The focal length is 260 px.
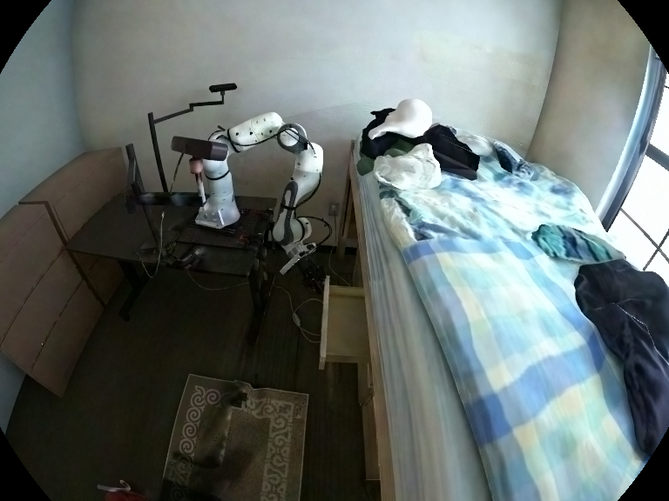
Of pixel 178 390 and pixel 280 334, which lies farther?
pixel 280 334

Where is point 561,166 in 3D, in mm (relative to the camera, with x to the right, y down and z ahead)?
(1528, -566, 1219)

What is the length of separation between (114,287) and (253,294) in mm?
1284

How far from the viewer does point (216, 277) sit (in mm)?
1838

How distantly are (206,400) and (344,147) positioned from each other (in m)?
1.755

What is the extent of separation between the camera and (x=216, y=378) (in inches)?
49.66

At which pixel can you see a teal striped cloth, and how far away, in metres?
(564, 242), 0.616 metres

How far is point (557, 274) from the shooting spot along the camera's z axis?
0.550m

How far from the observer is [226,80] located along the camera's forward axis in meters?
1.294

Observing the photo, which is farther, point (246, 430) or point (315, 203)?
point (315, 203)

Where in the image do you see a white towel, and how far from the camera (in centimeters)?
(425, 177), 80.9 centimeters

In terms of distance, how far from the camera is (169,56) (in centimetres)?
112.0

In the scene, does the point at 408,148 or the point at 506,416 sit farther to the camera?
the point at 408,148

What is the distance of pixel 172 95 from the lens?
130.2 cm

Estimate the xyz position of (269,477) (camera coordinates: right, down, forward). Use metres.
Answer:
(-0.312, 1.095, 0.888)

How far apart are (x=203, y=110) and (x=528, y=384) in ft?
6.531

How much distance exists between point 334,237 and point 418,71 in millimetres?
1392

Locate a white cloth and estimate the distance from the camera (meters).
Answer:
[408,123], 0.857 meters

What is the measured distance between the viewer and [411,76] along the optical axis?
130.5cm

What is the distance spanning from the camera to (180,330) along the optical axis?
144.8 centimetres
